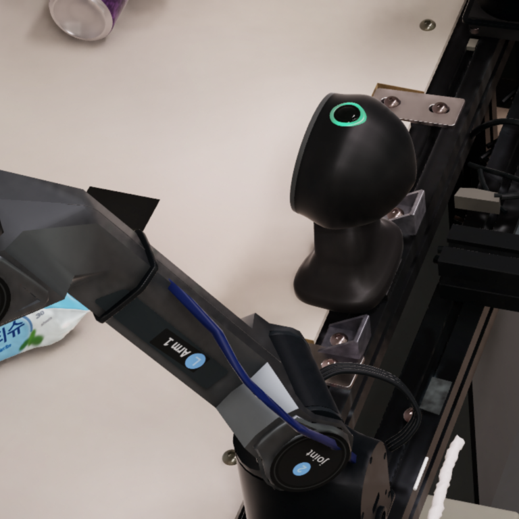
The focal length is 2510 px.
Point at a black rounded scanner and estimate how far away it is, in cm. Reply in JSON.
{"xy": [354, 189], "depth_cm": 174.4}
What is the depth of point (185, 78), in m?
2.035
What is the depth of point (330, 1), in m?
2.089
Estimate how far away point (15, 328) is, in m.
1.807
